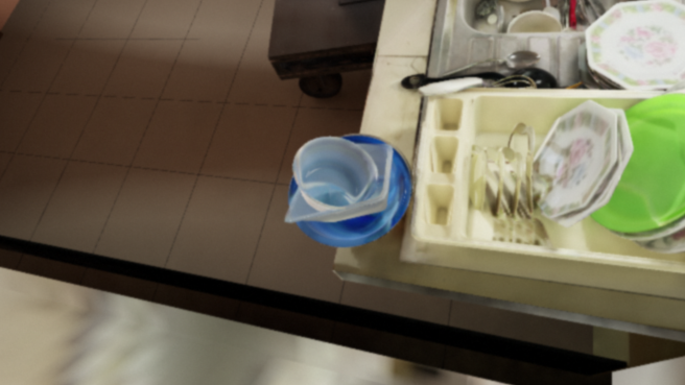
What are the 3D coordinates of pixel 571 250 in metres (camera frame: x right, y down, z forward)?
(0.329, 0.084, 0.680)

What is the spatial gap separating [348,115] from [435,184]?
1.306m

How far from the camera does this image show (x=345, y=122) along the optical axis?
2.014 meters

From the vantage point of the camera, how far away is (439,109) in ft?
2.782

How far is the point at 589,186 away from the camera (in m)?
0.683

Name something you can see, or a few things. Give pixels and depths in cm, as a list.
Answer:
- octagonal plate [623, 49]: 80.7 cm
- light blue round tub [331, 162]: 82.1 cm
- small white floral plate [586, 134]: 72.9 cm
- translucent plastic container [301, 205]: 78.4 cm

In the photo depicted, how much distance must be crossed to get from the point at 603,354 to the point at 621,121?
95.3 centimetres

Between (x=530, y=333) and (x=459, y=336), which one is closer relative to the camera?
(x=459, y=336)

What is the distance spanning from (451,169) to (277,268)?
112.4 centimetres

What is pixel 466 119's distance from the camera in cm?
80.0

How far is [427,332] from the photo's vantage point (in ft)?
4.478

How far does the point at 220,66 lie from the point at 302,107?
55.5 cm

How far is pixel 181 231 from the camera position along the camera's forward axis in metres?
1.984

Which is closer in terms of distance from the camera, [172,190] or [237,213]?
[237,213]

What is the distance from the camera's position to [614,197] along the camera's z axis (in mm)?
735

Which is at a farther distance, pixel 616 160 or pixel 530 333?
pixel 530 333

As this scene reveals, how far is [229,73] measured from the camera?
2.293m

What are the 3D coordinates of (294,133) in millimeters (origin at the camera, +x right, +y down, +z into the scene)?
(-213, -265, 2054)
